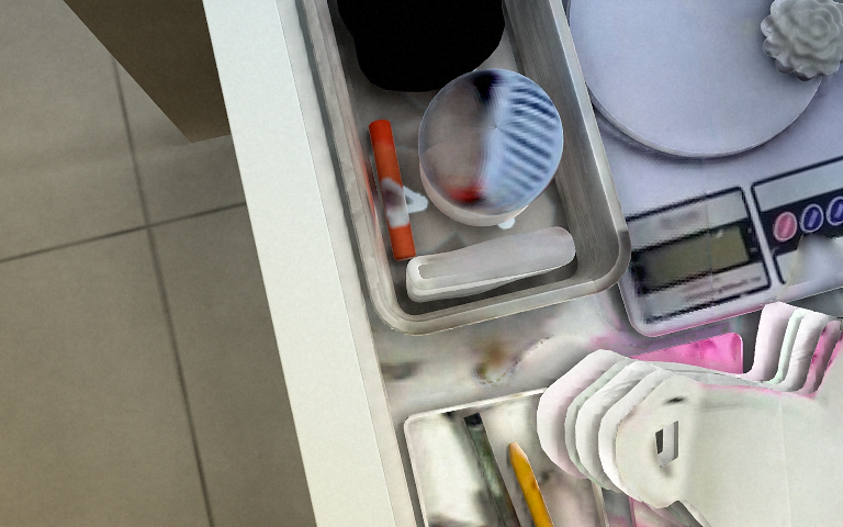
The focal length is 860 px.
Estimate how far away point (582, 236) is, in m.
0.441
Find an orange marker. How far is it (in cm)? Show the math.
Position in the image: (377, 132)
Opposite edges: (378, 119), (405, 259)
Span in the image = √((405 − 378)² + (259 − 119)²) = 143 px
Physical span ≈ 7.6 cm
Depth = focal length × physical span ÷ span in the image = 860 × 7.6 ÷ 143 = 45.7 cm
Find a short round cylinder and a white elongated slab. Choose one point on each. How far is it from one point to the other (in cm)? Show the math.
Short round cylinder: pixel (476, 123), depth ≈ 38.6 cm
White elongated slab: pixel (502, 256), depth ≈ 39.8 cm
Gap across the image ≈ 6.1 cm
Depth gap = 39.8 − 38.6 = 1.2 cm
Distance = √(gap across the image² + depth gap²) = √(6.1² + 1.2²) = 6.2 cm
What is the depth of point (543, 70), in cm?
43.9
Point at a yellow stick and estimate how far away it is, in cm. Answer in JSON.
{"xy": [526, 486], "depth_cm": 43.3}
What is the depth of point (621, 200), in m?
0.439
